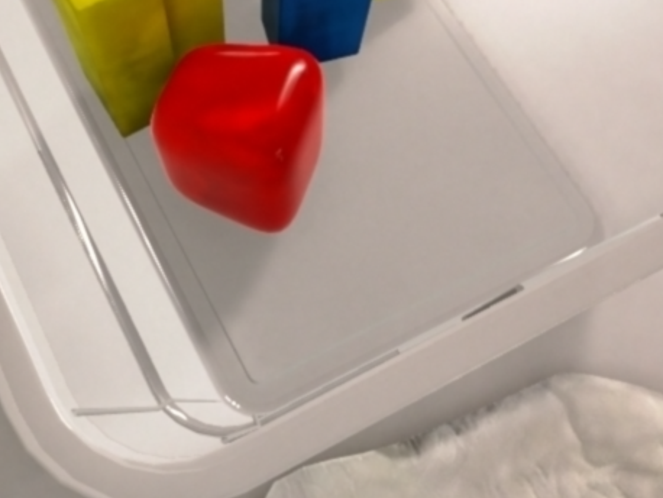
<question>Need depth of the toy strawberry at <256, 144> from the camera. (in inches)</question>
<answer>Around 6.4 inches.</answer>
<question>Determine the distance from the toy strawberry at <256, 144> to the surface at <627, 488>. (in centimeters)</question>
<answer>Around 14.9 centimeters.</answer>
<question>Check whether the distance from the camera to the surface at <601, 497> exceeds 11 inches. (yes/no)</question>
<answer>No.</answer>
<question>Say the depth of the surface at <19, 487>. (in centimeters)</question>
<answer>Around 17.2 centimeters.</answer>
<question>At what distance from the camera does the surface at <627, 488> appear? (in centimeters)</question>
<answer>Around 18.9 centimeters.</answer>
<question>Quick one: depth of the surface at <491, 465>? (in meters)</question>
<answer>Around 0.187 meters.</answer>
